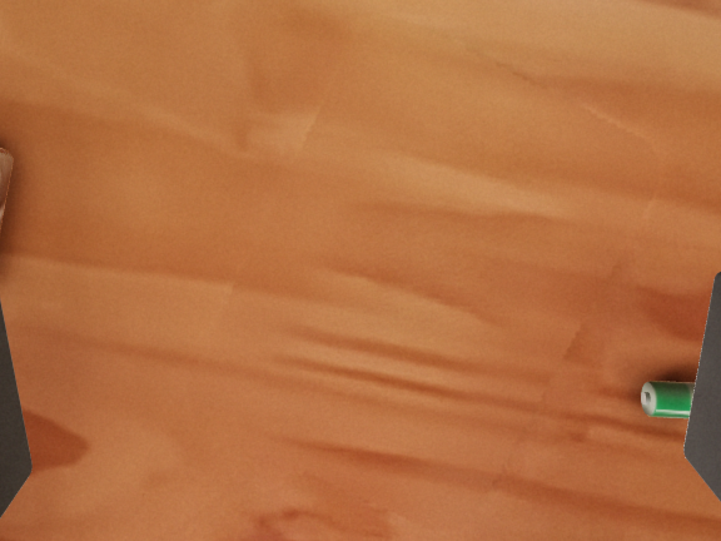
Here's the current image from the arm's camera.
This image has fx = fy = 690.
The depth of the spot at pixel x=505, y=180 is 198mm.
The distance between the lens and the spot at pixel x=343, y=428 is 205mm.
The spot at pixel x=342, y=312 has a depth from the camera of 202mm.
